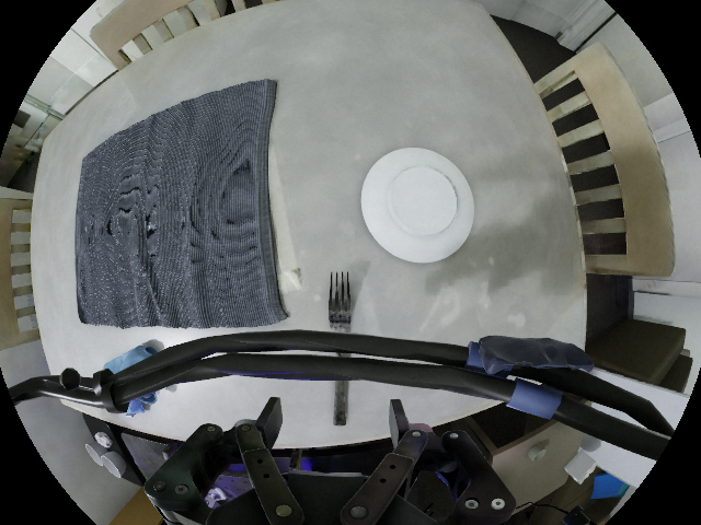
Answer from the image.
Input: Camera distance of point (x=322, y=480)?
Options: 46 mm | 74 mm
Output: 74 mm
Input: the depth at the wooden chair @ (x=616, y=265)?
Options: 260 mm | 376 mm
Output: 260 mm
Input: What distance is the dark placemat @ (x=211, y=246) from the camera at?
Options: 268 mm | 51 mm | 154 mm | 88 mm
Output: 268 mm
Input: Not the pixel distance, the real one: how far is the wooden chair @ (x=616, y=265) from the fork @ (x=341, y=322)?
Options: 925 mm | 472 mm
Output: 472 mm
Input: How far is it from point (x=229, y=201) over to point (x=177, y=277)?
Options: 25 mm | 70 mm | 118 mm | 42 mm
Output: 118 mm
Input: In this picture, how far from the camera is the white plate @ (x=398, y=188)?
Options: 122 mm | 262 mm | 563 mm | 57 mm
Output: 262 mm
